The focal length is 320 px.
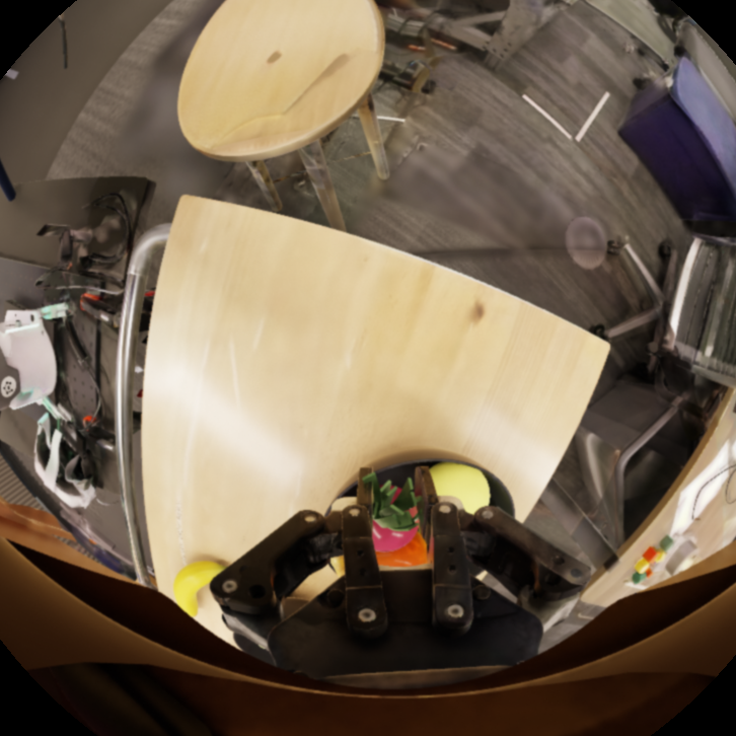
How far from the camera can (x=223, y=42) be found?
0.879 feet

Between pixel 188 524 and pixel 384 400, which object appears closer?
pixel 384 400

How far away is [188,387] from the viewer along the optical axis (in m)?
0.278

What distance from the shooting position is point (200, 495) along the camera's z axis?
1.017ft

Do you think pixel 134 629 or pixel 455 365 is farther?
pixel 455 365

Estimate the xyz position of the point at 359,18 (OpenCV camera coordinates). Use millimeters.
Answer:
(-16, -496, 261)

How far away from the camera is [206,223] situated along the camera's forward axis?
9.49 inches

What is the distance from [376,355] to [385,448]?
8.9cm

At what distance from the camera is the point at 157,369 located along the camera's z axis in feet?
0.899

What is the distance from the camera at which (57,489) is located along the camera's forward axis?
400 millimetres

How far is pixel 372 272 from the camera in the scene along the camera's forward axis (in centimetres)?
25.3

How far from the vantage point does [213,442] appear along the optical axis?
0.960 ft

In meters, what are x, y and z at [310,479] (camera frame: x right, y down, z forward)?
(-0.057, 0.109, 0.301)

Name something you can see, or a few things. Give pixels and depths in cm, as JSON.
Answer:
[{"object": "magenta vegetable", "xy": [396, 524], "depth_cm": 13.8}, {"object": "wooden stool", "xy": [287, 80], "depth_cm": 29.3}]

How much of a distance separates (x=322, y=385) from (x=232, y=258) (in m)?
0.137

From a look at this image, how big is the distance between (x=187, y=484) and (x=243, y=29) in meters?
0.638

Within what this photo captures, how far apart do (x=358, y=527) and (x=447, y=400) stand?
0.595 ft
